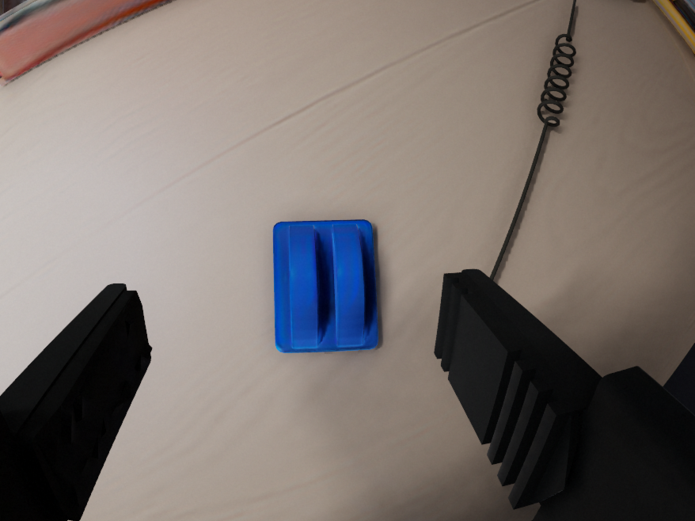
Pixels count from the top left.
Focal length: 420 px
Camera view: the black spring wire left or right of the gripper? Right.
How far is the yellow utility knife laterally from where the fingertips are in cm? Right: 26.1 centimetres.
On the wrist camera, does the arm need to shift up or down to be pointed dead at the yellow utility knife? Up.
how far do I still have to push forward to be even with the black spring wire
Report lengths in cm. ~10.8 centimetres.
